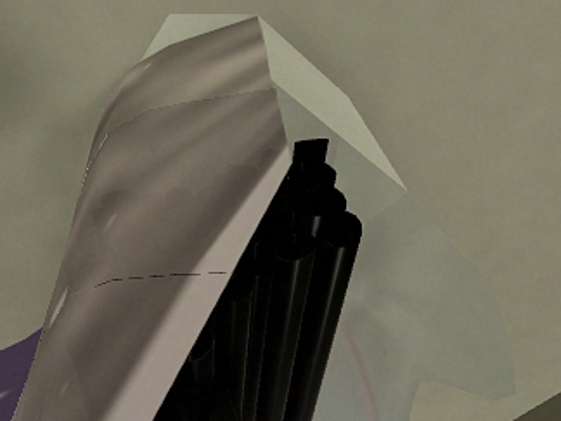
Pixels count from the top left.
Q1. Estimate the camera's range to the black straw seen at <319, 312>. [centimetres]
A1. 10.8 centimetres from the camera.

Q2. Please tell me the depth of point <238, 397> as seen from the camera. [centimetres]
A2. Roughly 11.6 centimetres.

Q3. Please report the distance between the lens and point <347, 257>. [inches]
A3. Maybe 3.9 inches.

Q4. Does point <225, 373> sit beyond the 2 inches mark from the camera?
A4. yes

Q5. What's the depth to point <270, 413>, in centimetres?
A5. 12.9 centimetres from the camera.

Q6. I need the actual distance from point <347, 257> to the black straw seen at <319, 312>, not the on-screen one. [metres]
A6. Just about 0.017 metres.

